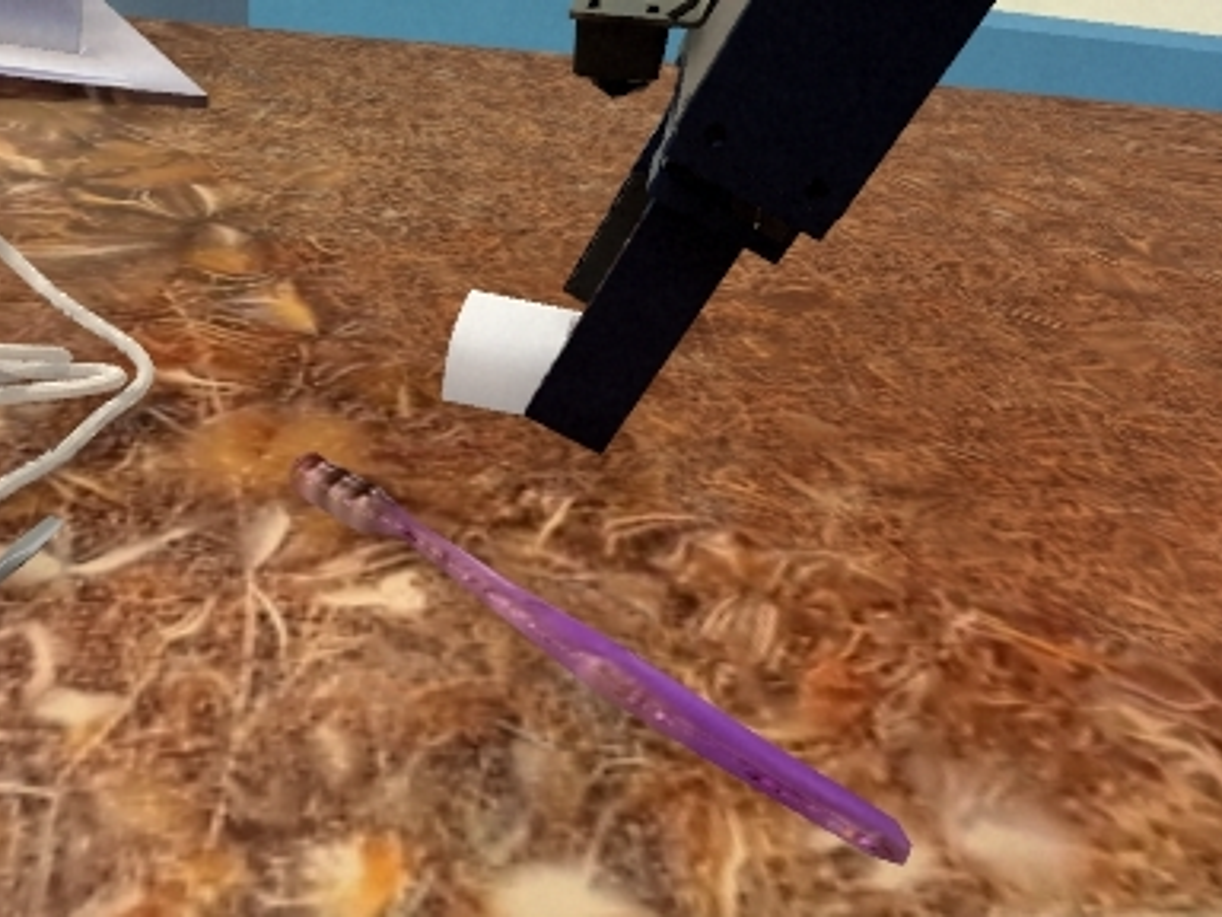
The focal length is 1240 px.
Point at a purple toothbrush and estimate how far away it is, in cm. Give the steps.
Location: (755, 753)
Edge pixels: (290, 463), (906, 859)
Size in the image = sqrt((906 - 290)^2 + (859 - 463)^2) = 732 px
True size ≈ 18.2 cm
Distance = focal length * true size / size in the image = 1240 * 18.2 / 732 = 30.8 cm
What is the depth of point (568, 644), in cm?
30.1
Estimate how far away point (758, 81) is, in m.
0.272
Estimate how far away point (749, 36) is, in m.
0.267
